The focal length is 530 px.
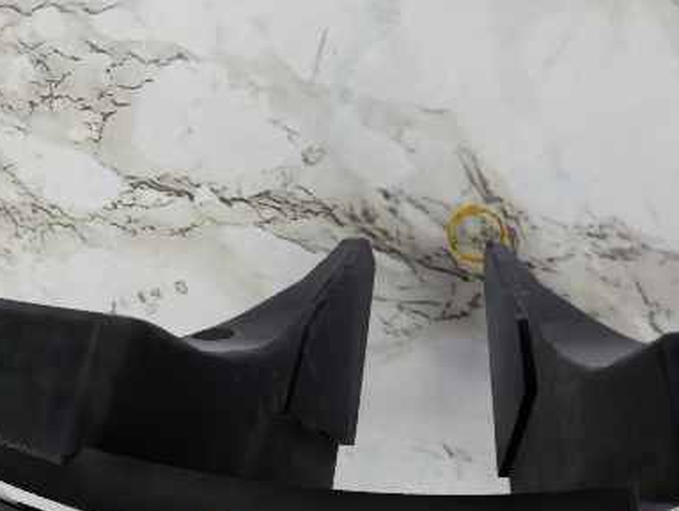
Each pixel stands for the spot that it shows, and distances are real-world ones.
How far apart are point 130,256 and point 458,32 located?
149 mm

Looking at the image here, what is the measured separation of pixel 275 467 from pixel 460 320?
0.382 feet

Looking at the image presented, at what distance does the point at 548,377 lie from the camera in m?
0.073

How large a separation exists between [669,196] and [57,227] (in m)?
0.242

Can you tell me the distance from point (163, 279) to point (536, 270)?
0.456ft

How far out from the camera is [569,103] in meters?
0.162

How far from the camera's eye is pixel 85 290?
20.9cm

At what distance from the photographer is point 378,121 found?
175 mm

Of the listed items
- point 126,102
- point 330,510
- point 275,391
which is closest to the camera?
point 330,510

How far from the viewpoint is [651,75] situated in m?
0.154

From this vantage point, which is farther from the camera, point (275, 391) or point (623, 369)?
point (275, 391)

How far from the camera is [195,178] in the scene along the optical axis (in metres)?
0.190

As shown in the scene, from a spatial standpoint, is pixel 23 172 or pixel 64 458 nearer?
pixel 64 458

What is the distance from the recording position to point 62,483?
34 mm

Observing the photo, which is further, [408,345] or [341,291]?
[408,345]

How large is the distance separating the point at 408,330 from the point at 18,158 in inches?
7.11

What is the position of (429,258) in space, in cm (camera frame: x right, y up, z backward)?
(3.1, -0.1, -18.1)

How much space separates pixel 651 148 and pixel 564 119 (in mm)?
34

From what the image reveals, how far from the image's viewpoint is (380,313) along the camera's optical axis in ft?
0.617

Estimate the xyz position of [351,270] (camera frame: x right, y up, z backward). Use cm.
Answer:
(0.3, -0.4, -12.7)

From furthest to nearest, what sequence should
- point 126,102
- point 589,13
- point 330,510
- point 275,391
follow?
point 126,102
point 589,13
point 275,391
point 330,510

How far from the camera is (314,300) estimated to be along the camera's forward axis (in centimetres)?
10.3

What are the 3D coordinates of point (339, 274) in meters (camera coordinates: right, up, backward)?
(0.000, -0.004, -0.123)
